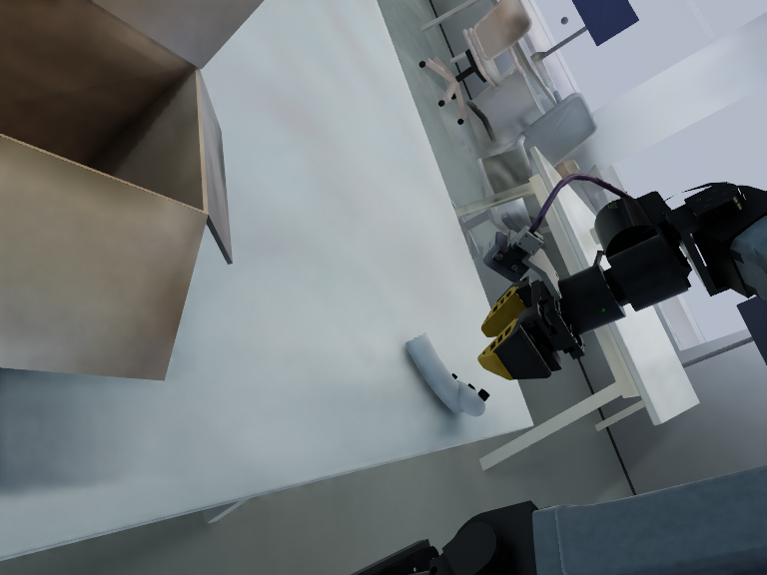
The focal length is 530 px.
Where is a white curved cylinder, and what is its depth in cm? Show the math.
Position in the image: (420, 353)
Edges: (408, 341), (483, 414)
Apparent span = √((483 − 408)² + (414 − 341)²) = 105 px
True span ≈ 12.8 cm
Depth = focal length × true span / apparent span = 530 × 12.8 / 105 = 64.6 cm
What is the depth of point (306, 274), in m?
0.53
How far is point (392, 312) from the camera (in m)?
0.65
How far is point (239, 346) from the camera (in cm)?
41.8
